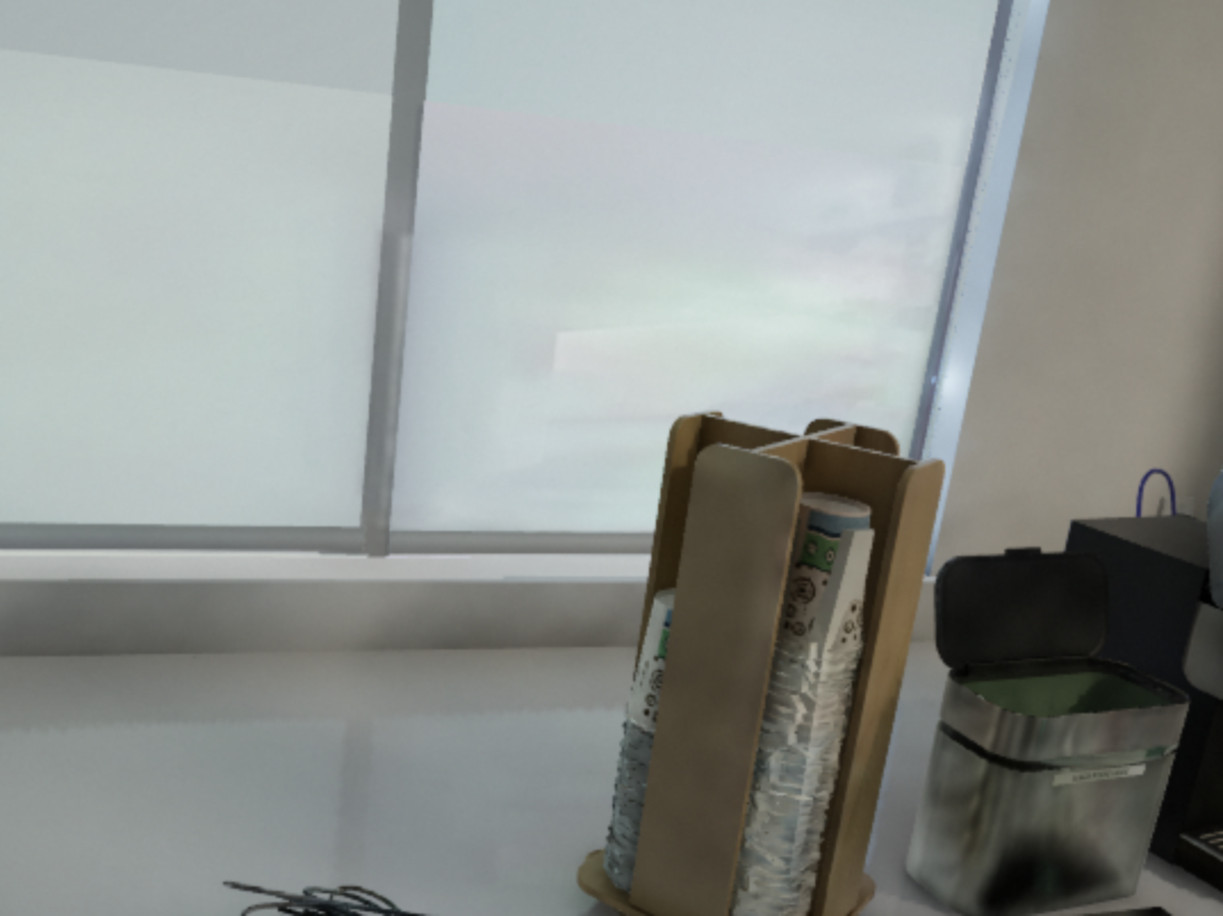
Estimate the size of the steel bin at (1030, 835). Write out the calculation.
Physical span ≈ 37.1 cm
Edge pixels: (1035, 913), (1071, 551)
Span in pixels = sqrt((1071 - 1035)^2 + (913 - 551)^2) = 364 px
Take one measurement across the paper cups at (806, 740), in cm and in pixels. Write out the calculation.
Physical span ≈ 6.9 cm
Edge pixels: (760, 732), (839, 747)
Span in pixels = sqrt((839 - 760)^2 + (747 - 732)^2) = 80 px
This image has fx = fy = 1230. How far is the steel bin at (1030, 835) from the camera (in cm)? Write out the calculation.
Distance = focal length * physical span / span in pixels = 1230 * 37.1 / 364 = 125.4 cm
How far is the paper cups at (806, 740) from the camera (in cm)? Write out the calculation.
Distance = focal length * physical span / span in pixels = 1230 * 6.9 / 80 = 106.1 cm
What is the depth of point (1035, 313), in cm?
184.5
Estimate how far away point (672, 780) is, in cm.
105.2
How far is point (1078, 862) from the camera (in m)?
1.214
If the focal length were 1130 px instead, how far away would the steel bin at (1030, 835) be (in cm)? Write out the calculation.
Distance = focal length * physical span / span in pixels = 1130 * 37.1 / 364 = 115.2 cm
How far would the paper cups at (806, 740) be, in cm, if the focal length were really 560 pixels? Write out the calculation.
Distance = focal length * physical span / span in pixels = 560 * 6.9 / 80 = 48.3 cm
